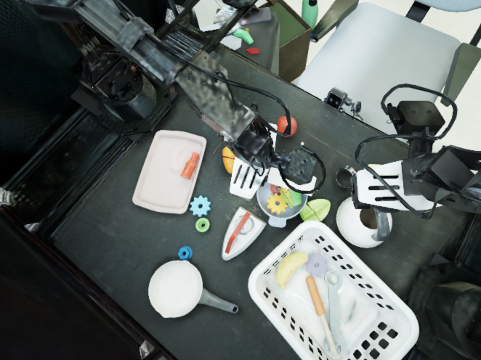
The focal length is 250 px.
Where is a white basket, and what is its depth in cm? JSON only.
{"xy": [366, 320], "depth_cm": 53.5}
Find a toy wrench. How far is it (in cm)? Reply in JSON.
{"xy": [336, 320], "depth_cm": 52.8}
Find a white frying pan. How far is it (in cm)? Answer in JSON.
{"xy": [174, 279], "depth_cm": 57.9}
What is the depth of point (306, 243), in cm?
58.9
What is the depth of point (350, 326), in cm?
53.3
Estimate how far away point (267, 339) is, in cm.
54.0
